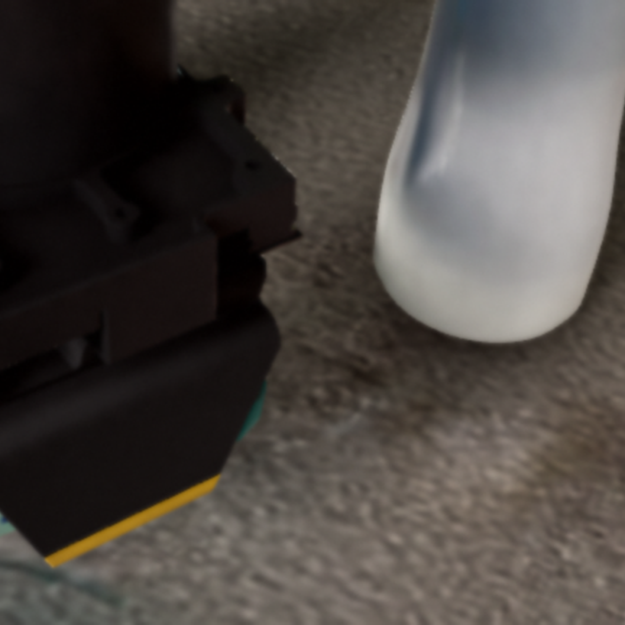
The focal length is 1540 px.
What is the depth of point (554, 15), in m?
0.38
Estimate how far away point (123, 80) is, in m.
0.23
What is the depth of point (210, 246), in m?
0.23
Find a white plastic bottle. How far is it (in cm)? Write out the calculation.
Pixel: (530, 193)
Edges: (395, 139), (614, 180)
Span in the image = √((614 − 395)² + (180 − 139)²) = 223 px
Physical span ≈ 6.3 cm
Depth = focal length × physical span ÷ span in the image = 1540 × 6.3 ÷ 223 = 43.5 cm
